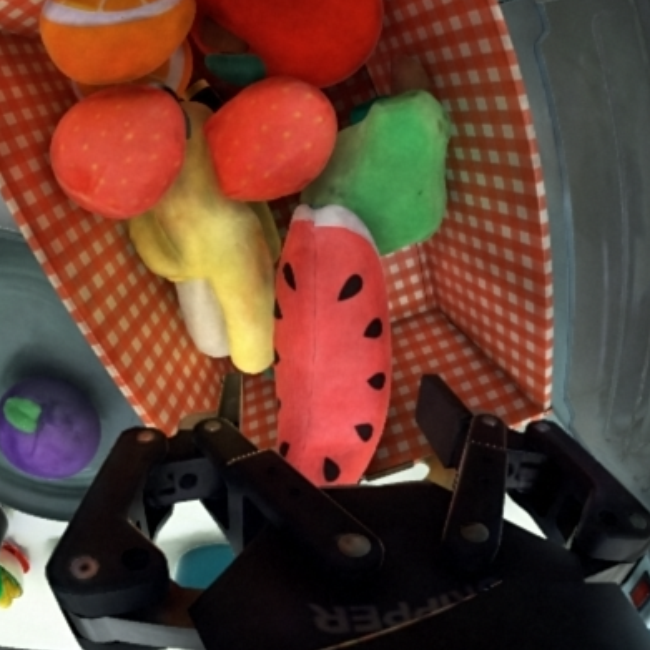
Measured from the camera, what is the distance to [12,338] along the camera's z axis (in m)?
0.232

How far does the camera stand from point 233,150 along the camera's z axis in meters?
0.148

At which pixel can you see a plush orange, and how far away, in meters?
(92, 42), 0.100 meters

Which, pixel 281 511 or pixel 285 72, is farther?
pixel 285 72

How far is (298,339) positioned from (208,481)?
0.236 feet

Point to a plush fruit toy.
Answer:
(266, 14)

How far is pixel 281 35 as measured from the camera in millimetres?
122

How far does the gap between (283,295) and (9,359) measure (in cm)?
21.6

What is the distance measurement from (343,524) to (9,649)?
1.848 meters

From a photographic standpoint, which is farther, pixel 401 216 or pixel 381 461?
pixel 381 461

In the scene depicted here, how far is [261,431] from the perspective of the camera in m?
0.229

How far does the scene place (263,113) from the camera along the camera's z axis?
0.457 ft

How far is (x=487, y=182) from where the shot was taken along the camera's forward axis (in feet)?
0.528

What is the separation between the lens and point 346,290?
0.160 meters

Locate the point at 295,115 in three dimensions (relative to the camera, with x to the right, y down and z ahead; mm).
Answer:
(-8, -75, 141)

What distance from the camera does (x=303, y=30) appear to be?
120 mm

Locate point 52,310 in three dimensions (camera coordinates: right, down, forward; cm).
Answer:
(-16.9, -1.1, 22.9)

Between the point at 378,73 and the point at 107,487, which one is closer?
the point at 107,487

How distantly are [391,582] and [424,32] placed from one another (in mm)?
180

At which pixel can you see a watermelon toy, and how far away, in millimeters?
[318, 334], 163 millimeters
